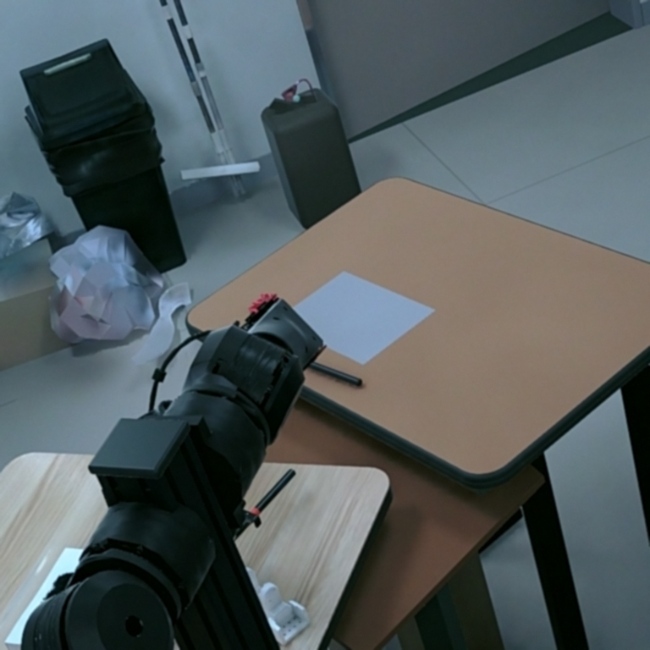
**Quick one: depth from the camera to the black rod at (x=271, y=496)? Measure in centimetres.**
around 193cm

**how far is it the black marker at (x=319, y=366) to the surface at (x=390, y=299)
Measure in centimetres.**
around 18cm

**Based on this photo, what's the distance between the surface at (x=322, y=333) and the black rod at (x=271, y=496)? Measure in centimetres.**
around 38cm

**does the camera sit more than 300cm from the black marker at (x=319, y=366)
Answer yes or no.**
no

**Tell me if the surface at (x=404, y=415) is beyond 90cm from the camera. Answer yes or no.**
yes

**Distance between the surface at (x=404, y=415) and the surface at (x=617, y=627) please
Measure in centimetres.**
around 80cm

